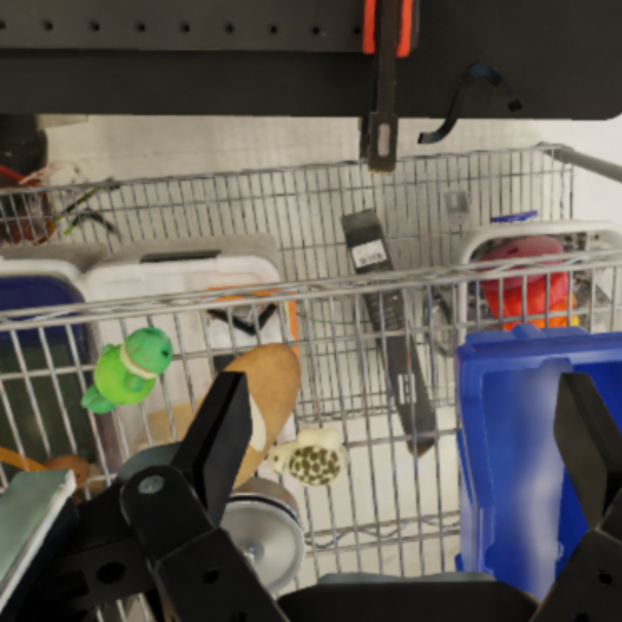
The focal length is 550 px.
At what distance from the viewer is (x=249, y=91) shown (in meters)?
0.35

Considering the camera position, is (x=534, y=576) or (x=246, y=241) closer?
(x=534, y=576)

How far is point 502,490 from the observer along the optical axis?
505mm

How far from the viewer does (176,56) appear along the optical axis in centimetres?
34.3

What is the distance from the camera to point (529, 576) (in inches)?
21.46

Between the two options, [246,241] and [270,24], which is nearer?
[270,24]

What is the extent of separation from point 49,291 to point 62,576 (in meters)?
0.82

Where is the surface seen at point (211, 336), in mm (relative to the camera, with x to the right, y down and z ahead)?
(-142, 32, 873)

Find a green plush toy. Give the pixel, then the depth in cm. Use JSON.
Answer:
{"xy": [116, 370], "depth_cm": 44.3}

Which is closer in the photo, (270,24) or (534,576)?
(270,24)

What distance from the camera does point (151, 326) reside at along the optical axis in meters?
0.46

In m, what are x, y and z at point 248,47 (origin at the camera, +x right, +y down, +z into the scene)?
(-0.037, -0.161, 0.328)

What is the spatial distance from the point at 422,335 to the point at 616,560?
1016 mm

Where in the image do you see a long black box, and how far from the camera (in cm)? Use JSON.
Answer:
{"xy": [356, 229], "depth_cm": 90.6}

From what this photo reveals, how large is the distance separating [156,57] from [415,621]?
0.34 meters

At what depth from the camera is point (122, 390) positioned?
445 mm

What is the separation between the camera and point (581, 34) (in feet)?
1.06

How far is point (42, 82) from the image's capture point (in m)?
0.35

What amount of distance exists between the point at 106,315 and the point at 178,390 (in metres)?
0.54
